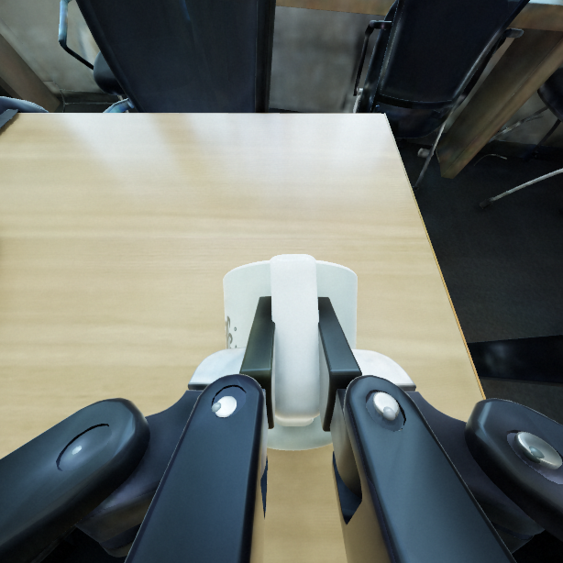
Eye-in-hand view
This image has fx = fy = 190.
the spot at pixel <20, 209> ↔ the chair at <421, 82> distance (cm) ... 130.8
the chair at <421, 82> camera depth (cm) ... 78.0
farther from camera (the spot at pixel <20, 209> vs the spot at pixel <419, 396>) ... spot at pixel <20, 209>
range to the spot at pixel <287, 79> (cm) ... 125.9
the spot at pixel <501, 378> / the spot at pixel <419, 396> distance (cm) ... 59.8
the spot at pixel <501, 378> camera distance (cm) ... 39.0
